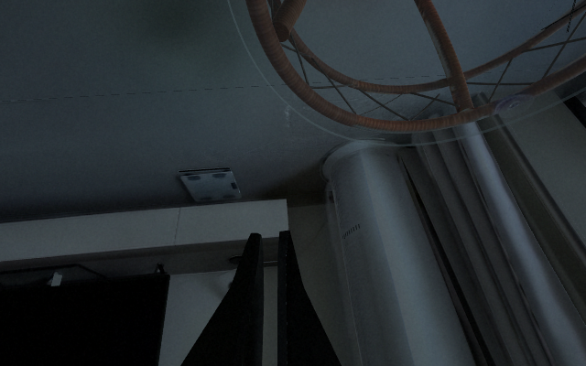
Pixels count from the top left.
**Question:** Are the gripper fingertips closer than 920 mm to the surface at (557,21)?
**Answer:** Yes

